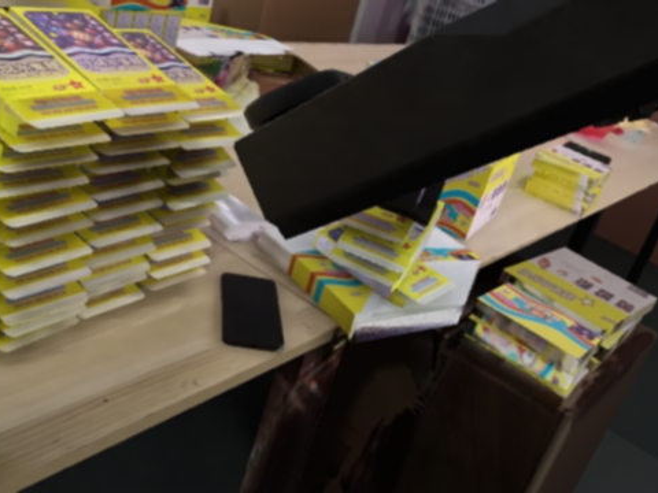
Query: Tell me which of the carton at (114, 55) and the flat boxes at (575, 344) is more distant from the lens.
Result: the flat boxes
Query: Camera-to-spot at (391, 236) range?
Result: roughly 98.2 cm
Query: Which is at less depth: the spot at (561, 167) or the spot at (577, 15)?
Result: the spot at (577, 15)
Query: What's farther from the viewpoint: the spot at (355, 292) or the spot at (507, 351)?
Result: the spot at (507, 351)
